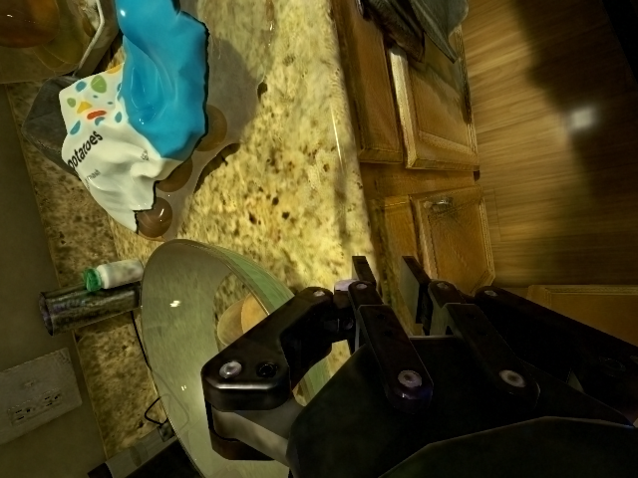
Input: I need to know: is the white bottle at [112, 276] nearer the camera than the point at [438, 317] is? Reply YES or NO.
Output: NO.
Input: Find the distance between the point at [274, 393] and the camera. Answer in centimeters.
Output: 7.6 cm or so.
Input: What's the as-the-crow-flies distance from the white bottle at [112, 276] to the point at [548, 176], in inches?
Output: Somewhere around 46.0 in.
